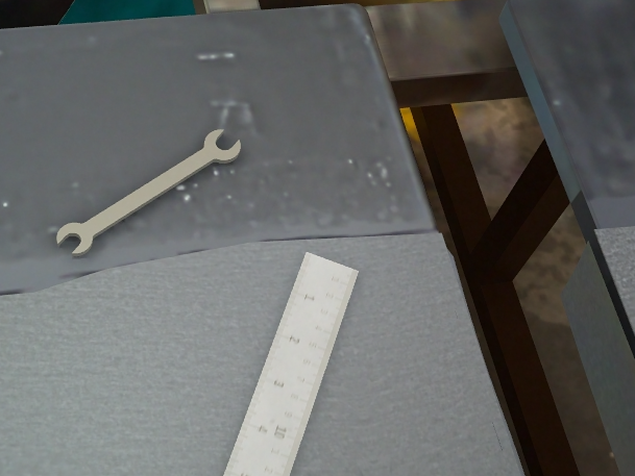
1. How far away from the viewer does the white ruler at x=309, y=312 sit?
A: 899 millimetres
B: 592 millimetres
B
2. Camera-to-small wrench at x=176, y=177 range?
A: 882 millimetres
B: 614 millimetres
B
3. Checking: how far is the point at x=318, y=328 from my camera right now?
A: 861 millimetres
B: 589 millimetres
C: 1260 millimetres
B
4. depth from camera for the point at x=299, y=324
A: 884 millimetres
B: 588 millimetres
B
5. Are the camera and the point at x=322, y=374 less than 340 millimetres apart?
A: No
B: Yes
A
